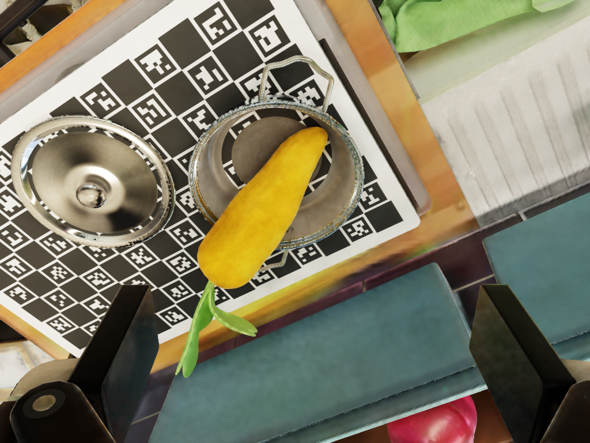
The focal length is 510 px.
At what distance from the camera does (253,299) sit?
0.385 metres

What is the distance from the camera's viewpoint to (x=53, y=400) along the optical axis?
90mm

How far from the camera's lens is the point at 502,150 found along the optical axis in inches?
13.99

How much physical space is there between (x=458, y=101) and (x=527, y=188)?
0.092 m

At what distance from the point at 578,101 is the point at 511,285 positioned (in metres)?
0.138

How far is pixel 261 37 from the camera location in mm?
265

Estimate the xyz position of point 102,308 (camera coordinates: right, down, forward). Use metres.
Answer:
(-0.147, 0.067, 0.387)

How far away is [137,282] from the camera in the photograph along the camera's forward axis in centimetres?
37.1

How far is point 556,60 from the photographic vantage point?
0.318 metres

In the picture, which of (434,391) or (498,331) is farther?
(434,391)

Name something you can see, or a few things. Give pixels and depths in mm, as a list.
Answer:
- steel lid [86, 195]: 307 mm
- carrot [284, 179]: 282 mm
- steel pot [322, 210]: 323 mm

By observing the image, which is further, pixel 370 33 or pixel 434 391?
pixel 370 33

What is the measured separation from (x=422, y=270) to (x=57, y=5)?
30.21 inches

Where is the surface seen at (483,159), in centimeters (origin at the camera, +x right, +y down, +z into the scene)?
(13.3, -4.4, 35.9)

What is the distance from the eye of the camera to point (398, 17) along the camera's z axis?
0.368 metres

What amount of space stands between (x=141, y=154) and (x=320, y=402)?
184 mm

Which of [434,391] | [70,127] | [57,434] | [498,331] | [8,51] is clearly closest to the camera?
[57,434]

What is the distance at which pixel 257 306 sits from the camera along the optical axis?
17.39 inches
